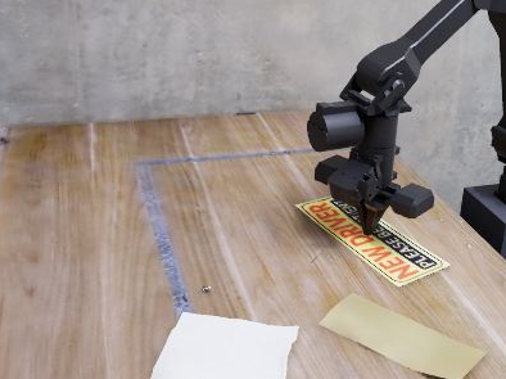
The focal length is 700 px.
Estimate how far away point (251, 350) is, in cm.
80.8
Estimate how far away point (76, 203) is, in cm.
110.0
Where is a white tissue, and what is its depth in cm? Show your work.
Location: (211, 348)
Endpoints: (162, 352), (286, 372)
Size in the image = √((286 - 162)² + (372 - 352)²) = 126 px
True size ≈ 14.5 cm
Depth = focal length × true size / size in the image = 700 × 14.5 / 126 = 80.6 cm
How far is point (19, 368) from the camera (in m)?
0.75
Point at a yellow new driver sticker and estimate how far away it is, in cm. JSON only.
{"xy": [393, 258], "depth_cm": 102.0}
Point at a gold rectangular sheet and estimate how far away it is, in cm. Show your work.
Location: (362, 317)
Endpoints: (332, 308), (470, 370)
Size in the image = √((470 - 332)² + (370 - 308)²) = 151 px
True size ≈ 18.8 cm
Depth = focal length × true size / size in the image = 700 × 18.8 / 151 = 87.2 cm
